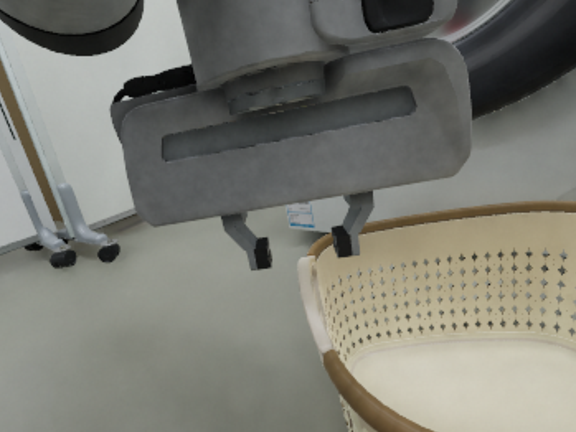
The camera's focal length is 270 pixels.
**depth from camera for the cream basket seen at (553, 411)
A. 10 in
B. 5 in
C. 20 in**
A. 10 in

**depth from camera for the spot at pixel (400, 71)
Measure in inches. Roughly is fine.**
5 in

**depth from camera for the spot at pixel (241, 150)
A. 10 in
B. 6 in
C. 4 in
D. 17 in**
B. 6 in

